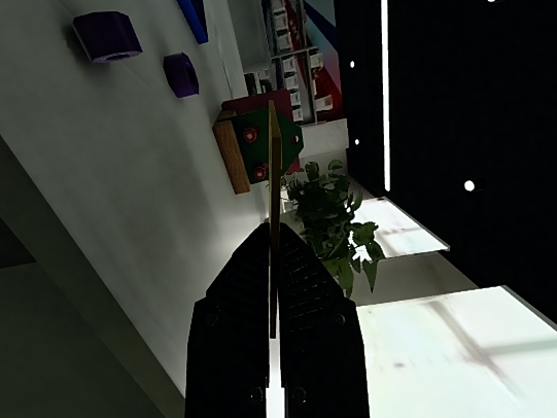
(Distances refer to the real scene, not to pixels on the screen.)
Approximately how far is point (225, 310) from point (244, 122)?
0.339 meters

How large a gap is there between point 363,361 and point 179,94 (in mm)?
266

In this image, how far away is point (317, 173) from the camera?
2.314 feet

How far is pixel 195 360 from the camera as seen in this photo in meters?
0.077

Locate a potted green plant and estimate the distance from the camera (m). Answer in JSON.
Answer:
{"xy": [320, 211], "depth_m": 0.672}

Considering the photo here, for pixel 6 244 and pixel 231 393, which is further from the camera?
pixel 6 244

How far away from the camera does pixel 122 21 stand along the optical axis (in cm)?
11.5

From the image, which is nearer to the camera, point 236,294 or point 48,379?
point 236,294

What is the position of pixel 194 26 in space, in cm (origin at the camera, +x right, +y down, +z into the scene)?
(-12.7, -27.5, 32.5)

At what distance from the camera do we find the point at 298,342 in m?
0.084

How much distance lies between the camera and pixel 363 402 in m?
0.073

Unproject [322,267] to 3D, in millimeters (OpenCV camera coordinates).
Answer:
(19, 26, 103)

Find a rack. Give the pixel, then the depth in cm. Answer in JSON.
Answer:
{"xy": [228, 135], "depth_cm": 35.4}

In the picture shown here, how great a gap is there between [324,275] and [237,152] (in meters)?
0.312

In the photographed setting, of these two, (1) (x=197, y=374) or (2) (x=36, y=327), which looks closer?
(1) (x=197, y=374)

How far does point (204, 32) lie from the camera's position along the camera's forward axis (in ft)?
1.111

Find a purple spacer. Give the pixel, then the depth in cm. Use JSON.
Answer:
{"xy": [112, 41], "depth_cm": 11.4}

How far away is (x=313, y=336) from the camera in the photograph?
0.085m

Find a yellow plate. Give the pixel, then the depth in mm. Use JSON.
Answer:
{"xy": [275, 186], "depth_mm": 92}

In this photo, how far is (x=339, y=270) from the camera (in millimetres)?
729

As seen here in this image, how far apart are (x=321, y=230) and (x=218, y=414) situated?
2.736ft
